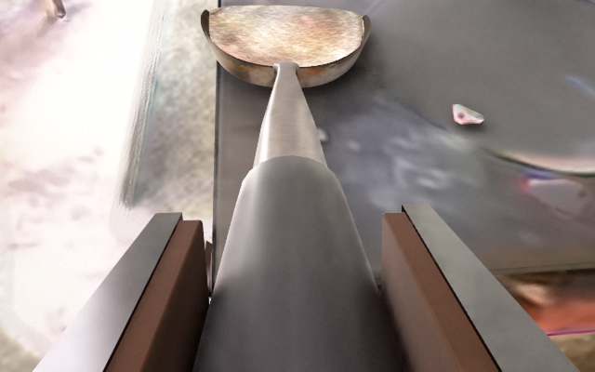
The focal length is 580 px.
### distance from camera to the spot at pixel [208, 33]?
35.3 centimetres

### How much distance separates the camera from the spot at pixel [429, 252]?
6.6 centimetres

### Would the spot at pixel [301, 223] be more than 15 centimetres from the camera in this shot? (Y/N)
N

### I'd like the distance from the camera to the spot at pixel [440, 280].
6.0 centimetres

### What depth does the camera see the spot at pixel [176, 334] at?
6.0 centimetres

